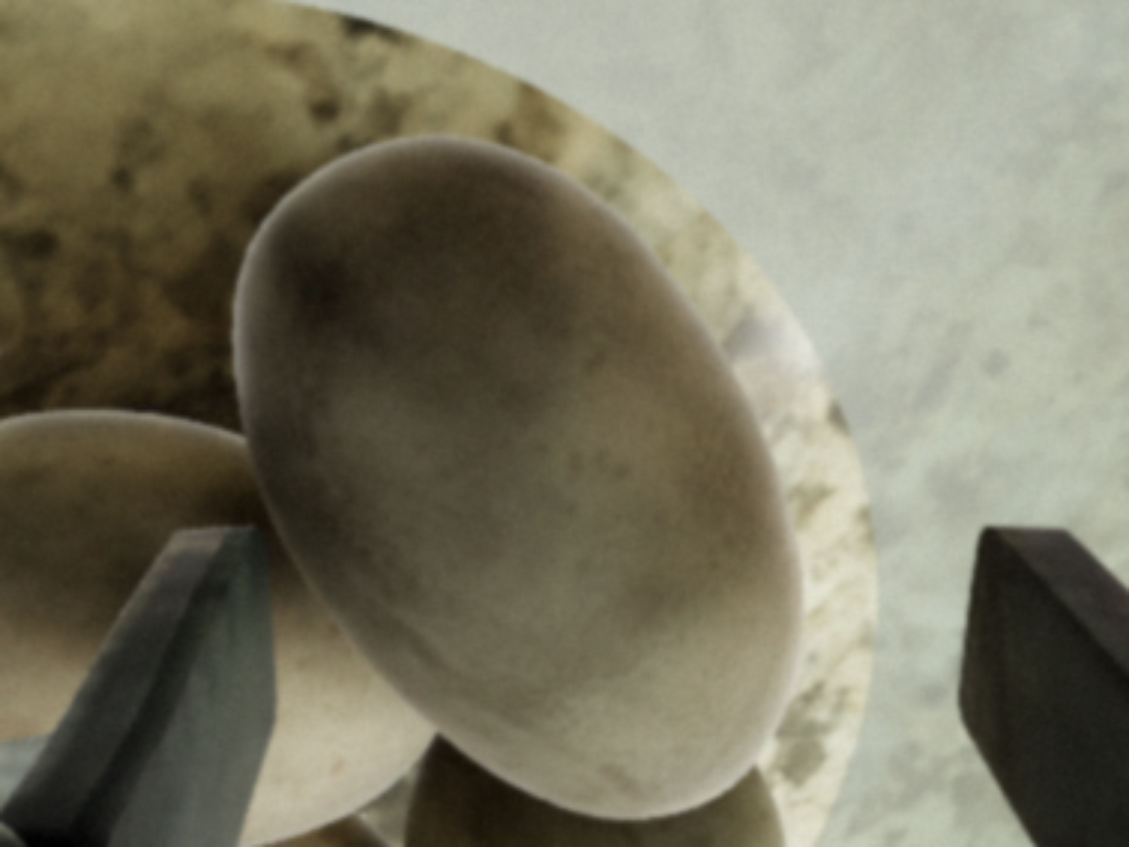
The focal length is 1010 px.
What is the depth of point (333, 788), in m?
0.119
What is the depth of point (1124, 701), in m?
0.070
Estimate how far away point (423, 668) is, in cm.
9.4
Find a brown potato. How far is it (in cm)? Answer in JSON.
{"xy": [384, 369], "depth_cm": 8.4}
